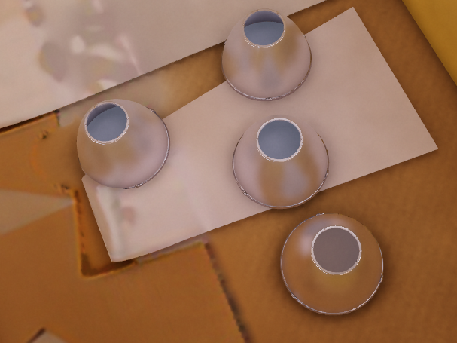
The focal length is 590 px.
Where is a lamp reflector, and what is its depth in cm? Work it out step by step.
Pixel: (298, 252)
Edge pixels: (280, 263), (383, 263)
Span in the image = 383 - 280 = 103 px
Physical span: about 6.9 cm
Distance = focal length * physical span / span in the image = 590 * 6.9 / 103 = 39.5 cm
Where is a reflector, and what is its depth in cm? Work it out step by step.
Pixel: (269, 169)
Edge pixels: (247, 129), (313, 196)
Span in the image = sqrt((313 - 247)^2 + (196 - 129)^2) = 94 px
Physical span: about 6.8 cm
Distance = focal length * physical span / span in the image = 590 * 6.8 / 94 = 42.7 cm
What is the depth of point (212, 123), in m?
0.450
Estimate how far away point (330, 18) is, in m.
0.475
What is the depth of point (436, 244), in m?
0.415
